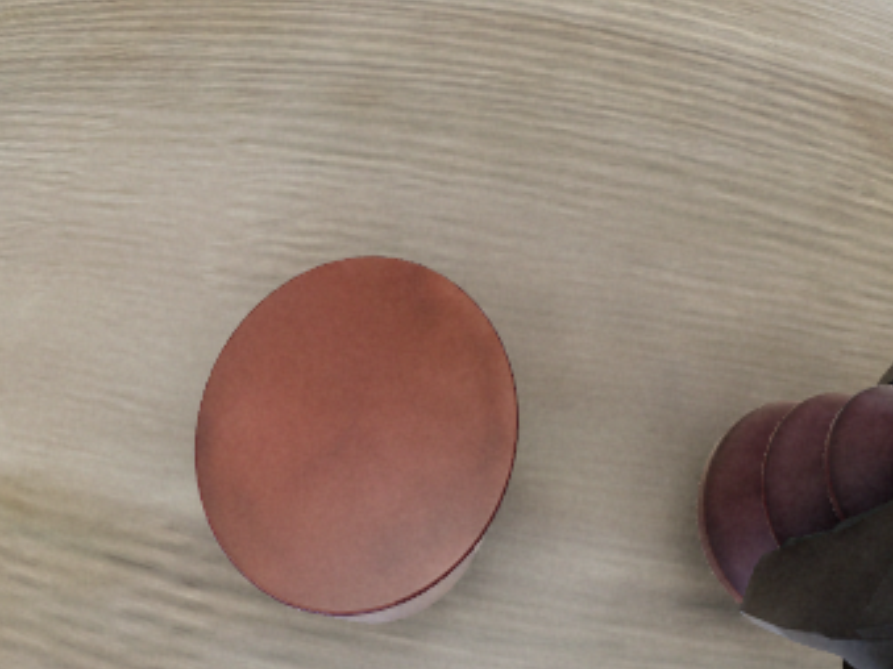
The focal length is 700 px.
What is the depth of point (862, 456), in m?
0.065
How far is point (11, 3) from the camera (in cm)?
17.5
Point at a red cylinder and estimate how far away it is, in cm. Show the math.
Location: (327, 425)
Endpoints: (274, 600), (437, 274)
Size in the image = sqrt((437 - 274)^2 + (600 - 274)^2) = 364 px
Physical size: about 4.1 cm
Distance from the camera = focal length * physical size / size in the image = 700 * 4.1 / 364 = 7.9 cm
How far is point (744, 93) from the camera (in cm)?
13.6
